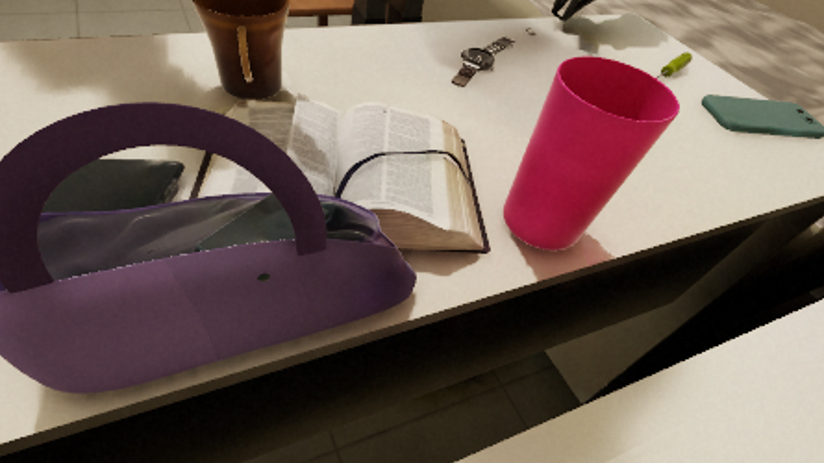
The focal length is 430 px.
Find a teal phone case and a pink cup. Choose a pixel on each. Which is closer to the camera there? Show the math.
Teal phone case: pixel (806, 126), depth ~ 57.4 cm
Pink cup: pixel (560, 176), depth ~ 32.0 cm
Depths: 32.0 < 57.4
Closer: pink cup
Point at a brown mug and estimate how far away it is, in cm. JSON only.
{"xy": [258, 25], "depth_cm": 39.5}
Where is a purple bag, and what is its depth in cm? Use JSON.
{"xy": [126, 321], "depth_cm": 20.8}
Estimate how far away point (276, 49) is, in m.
0.434
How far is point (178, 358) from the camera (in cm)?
25.0
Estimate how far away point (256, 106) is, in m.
0.417
